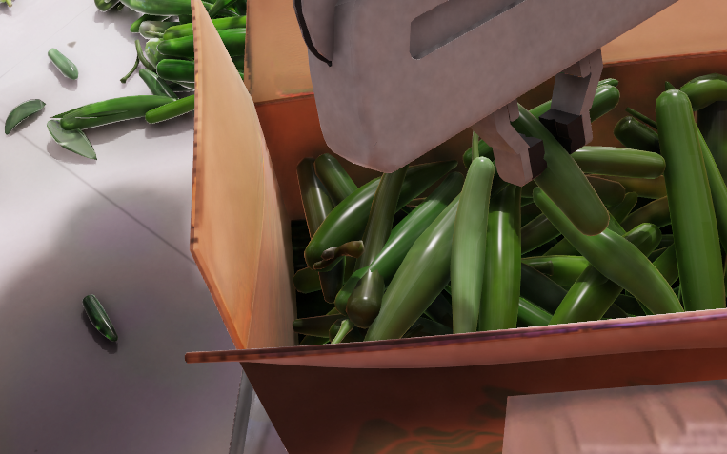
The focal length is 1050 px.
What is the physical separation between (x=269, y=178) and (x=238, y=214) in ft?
0.252

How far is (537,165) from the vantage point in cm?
47.1

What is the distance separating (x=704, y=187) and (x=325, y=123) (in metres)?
0.240

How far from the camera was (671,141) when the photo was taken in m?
0.563

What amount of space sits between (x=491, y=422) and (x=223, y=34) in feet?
1.851

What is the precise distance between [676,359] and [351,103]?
20.1cm

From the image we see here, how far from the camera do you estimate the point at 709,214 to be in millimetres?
556

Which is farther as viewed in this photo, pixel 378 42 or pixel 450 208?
pixel 450 208

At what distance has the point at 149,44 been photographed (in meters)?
1.018

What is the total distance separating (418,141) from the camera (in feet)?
1.354

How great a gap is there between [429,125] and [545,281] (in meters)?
0.188

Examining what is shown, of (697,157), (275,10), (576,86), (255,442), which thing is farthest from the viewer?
(255,442)

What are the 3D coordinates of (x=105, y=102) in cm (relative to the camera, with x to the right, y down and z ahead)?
(-24.4, -11.8, 98.1)

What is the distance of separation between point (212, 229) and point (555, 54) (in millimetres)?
163

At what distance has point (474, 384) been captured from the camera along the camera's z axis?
0.493 metres

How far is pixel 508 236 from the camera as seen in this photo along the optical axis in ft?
1.825

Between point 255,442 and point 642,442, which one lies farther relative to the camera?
point 255,442

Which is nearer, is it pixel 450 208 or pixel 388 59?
pixel 388 59

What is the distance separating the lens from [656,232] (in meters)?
0.575

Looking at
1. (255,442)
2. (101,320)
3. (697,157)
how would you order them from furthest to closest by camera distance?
(101,320), (255,442), (697,157)

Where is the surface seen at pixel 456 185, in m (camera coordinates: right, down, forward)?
(0.054, -0.024, 0.614)

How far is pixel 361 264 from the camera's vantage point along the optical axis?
557 millimetres

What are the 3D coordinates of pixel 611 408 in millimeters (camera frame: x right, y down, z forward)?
(89, 66, 380)
